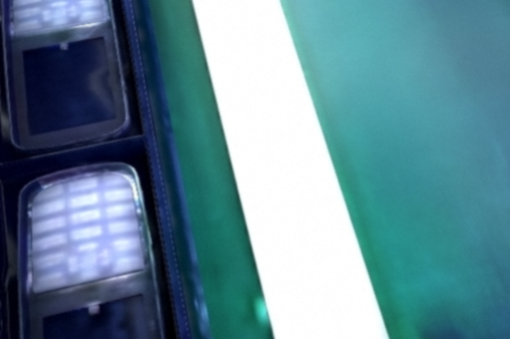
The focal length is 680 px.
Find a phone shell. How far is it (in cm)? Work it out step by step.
Pixel: (91, 250)
Edge pixels: (18, 298), (159, 290)
Apparent span = sqrt((159 - 18)**2 + (298 - 290)**2) = 141 px
Real span ~ 5.4 cm
Depth = focal length * real span / apparent span = 680 * 5.4 / 141 = 26.0 cm
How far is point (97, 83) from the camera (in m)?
0.324
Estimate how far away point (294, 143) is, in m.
0.318
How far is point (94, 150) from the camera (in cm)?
29.3
